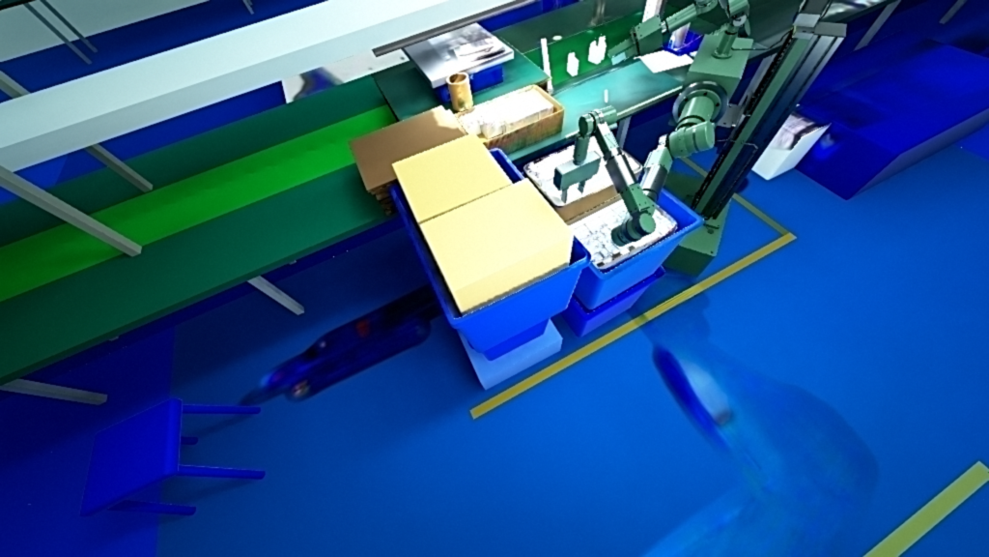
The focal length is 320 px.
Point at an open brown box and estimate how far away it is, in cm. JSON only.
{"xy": [518, 140], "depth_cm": 127.7}
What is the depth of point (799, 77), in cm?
104.3
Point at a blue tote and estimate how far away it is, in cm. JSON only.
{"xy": [597, 287], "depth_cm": 112.9}
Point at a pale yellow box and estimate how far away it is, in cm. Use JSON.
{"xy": [437, 181], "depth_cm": 95.4}
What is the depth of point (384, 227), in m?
2.18
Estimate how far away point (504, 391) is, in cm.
153.6
